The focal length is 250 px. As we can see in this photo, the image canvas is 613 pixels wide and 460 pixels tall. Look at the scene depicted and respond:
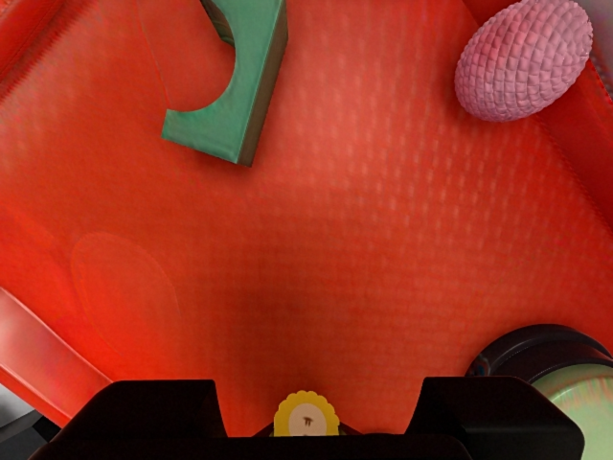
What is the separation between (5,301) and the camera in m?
0.126

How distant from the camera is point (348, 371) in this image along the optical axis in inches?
5.70

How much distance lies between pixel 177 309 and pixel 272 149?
0.098 metres

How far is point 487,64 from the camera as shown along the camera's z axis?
8.9 cm

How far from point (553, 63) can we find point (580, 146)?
6.2 cm

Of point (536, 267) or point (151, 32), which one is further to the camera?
point (536, 267)

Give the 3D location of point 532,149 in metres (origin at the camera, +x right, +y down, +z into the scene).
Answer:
(0.112, -0.040, 0.123)

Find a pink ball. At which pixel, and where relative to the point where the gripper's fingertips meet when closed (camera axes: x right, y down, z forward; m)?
(529,72), offset (0.077, -0.159, -0.046)

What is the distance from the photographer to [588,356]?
0.121 meters

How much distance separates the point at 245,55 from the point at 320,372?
0.157 metres

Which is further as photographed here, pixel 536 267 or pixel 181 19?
pixel 536 267

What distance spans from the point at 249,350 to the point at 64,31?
17.3 cm

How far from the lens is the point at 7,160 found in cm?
11.5

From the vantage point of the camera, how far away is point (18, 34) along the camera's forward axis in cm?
10.1

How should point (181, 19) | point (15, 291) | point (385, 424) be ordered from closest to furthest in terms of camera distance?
1. point (181, 19)
2. point (15, 291)
3. point (385, 424)

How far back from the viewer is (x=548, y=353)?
0.127 m

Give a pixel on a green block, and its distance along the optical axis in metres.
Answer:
(219, 138), 0.089 metres

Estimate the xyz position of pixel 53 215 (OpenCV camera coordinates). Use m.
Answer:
(-0.124, -0.007, 0.121)

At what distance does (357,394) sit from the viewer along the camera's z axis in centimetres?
14.8
